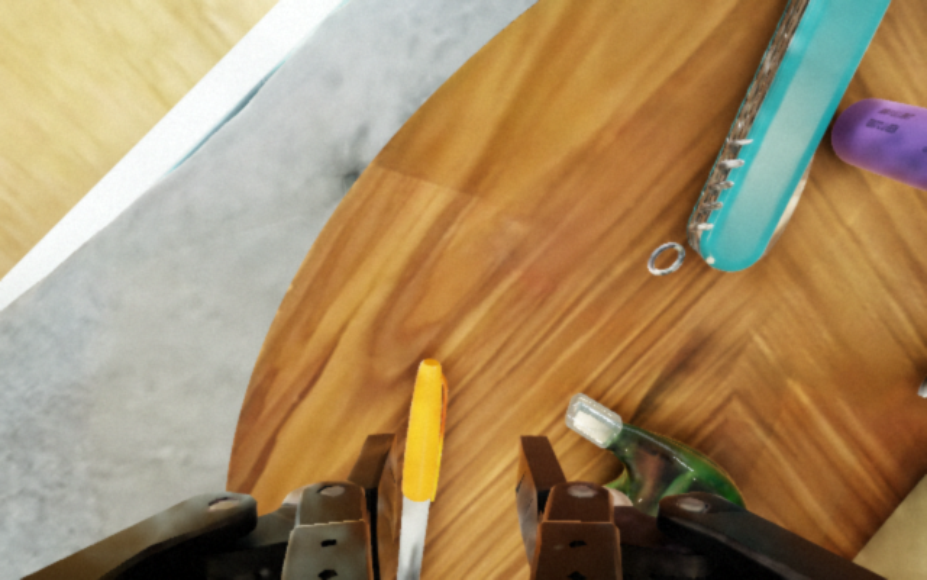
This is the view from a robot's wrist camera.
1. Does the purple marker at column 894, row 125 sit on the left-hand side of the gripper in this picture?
nope
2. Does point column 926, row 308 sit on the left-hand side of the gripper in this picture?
nope
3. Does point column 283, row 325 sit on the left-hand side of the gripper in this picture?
yep
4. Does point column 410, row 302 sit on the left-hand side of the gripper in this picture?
yep
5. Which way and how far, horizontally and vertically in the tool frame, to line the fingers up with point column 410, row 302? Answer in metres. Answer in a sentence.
To center point column 410, row 302 on the tool axis, the gripper moves 0.015 m left and 0.037 m up.
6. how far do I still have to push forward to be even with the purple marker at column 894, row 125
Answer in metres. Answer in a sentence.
The forward offset of the purple marker at column 894, row 125 from the gripper's fingertips along the tool axis is 0.005 m.
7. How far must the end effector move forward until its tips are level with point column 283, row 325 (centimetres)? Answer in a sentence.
The remaining forward travel before the fingers are even with point column 283, row 325 is 5.4 cm.
